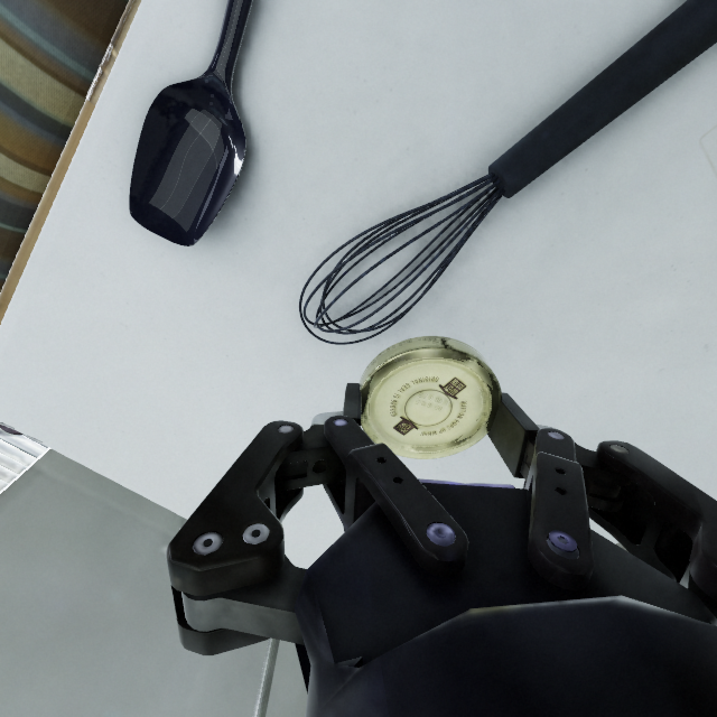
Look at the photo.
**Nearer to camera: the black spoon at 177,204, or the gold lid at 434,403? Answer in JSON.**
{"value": "gold lid"}

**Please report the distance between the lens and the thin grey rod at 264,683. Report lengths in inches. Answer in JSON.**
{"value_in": 18.0}

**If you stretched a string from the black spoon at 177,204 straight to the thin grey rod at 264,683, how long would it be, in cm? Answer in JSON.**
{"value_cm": 57.4}

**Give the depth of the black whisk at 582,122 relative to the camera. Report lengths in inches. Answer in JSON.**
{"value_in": 6.8}

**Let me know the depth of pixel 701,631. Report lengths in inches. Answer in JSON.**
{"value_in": 1.5}

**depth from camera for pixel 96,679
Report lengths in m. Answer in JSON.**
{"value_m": 0.547}

